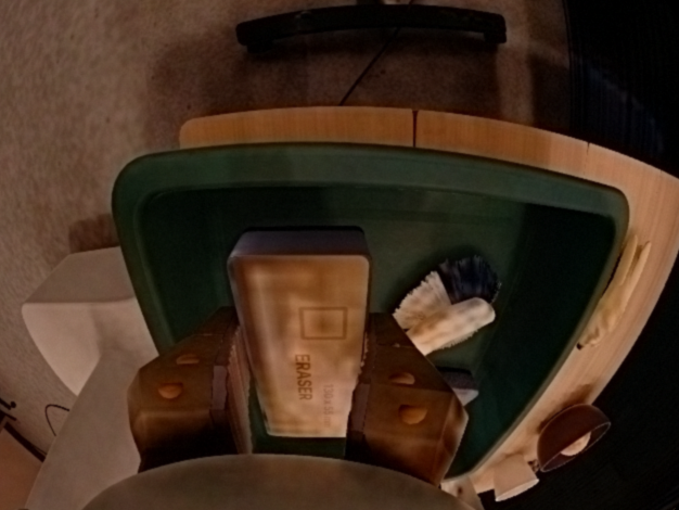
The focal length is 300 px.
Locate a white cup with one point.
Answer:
[505,473]

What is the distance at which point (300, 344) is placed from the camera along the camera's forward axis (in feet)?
0.407

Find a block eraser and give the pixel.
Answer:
[299,269]

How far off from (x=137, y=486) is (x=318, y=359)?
0.352 ft

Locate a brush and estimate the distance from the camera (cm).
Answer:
(442, 303), 18.5 cm

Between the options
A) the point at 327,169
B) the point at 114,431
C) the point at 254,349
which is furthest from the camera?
the point at 114,431

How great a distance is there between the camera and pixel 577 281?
0.503ft

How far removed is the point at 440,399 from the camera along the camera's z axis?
6.3 centimetres

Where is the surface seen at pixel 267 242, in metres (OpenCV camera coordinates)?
(-0.028, -0.005, 0.114)

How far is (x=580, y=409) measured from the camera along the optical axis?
31.3 centimetres

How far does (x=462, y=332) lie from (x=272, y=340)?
12.8 cm

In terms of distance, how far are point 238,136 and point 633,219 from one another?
0.365 m

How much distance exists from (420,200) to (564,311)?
0.130 m

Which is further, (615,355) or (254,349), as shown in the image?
(615,355)

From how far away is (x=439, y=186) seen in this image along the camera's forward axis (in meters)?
0.105

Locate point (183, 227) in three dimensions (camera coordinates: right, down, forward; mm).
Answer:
(-84, -15, 145)

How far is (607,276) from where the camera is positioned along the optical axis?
13.4cm

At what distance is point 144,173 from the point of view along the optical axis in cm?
9.4

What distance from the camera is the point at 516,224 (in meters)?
0.189

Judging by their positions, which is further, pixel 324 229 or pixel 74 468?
pixel 74 468

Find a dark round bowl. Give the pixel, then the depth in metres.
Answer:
(575, 421), 0.299 metres
